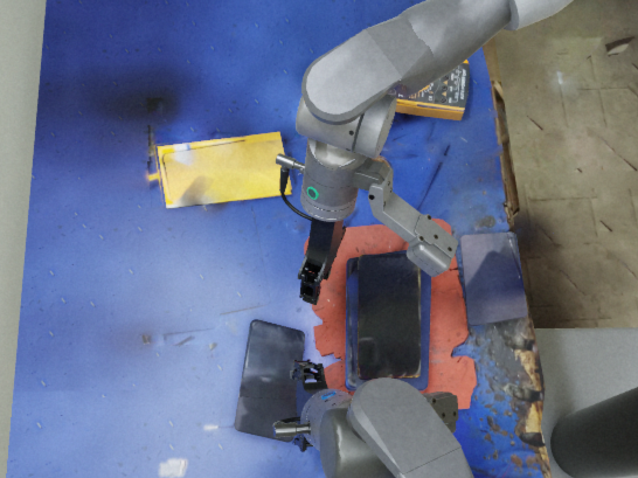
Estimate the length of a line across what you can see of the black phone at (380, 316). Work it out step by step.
True size ≈ 7.8 cm
Endpoints: (357, 316), (420, 316)
Apparent size = 420 - 357 = 63 px
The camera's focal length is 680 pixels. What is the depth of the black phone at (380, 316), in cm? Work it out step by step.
Distance from the camera = focal length × true size / apparent size = 680 × 7.8 / 63 = 84.2 cm
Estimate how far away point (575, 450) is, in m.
1.197
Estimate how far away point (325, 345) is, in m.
0.858
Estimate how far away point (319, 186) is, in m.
0.656
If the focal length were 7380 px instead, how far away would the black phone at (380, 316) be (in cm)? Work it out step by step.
Distance from the camera = focal length × true size / apparent size = 7380 × 7.8 / 63 = 913.7 cm
